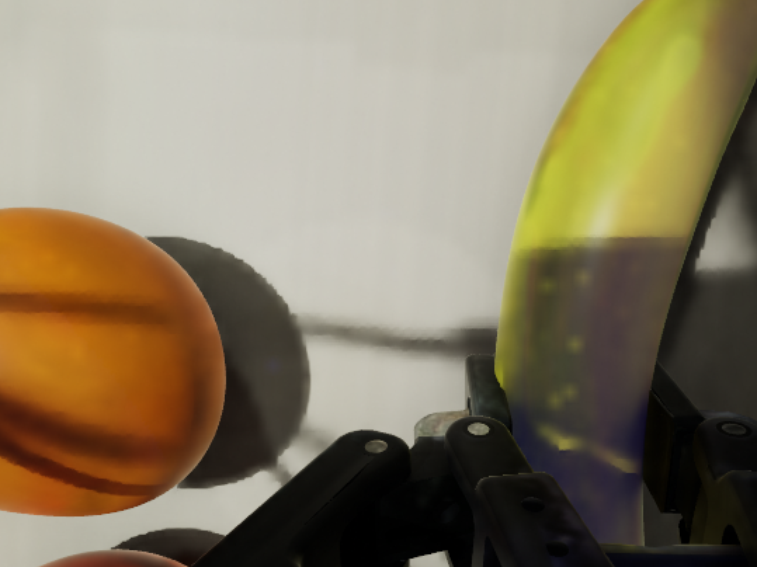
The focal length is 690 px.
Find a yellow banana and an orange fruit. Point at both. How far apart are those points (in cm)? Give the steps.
Yellow banana: at (673, 73), depth ≈ 13.0 cm
Orange fruit: at (111, 406), depth ≈ 13.1 cm
Offset in the image plane ≈ 12.4 cm
Depth offset = 13.1 - 13.0 = 0.1 cm
Distance = √(offset in the image plane² + depth offset²) = √(12.4² + 0.1²) = 12.4 cm
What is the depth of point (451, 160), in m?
0.183
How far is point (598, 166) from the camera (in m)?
0.131
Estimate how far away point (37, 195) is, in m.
0.188
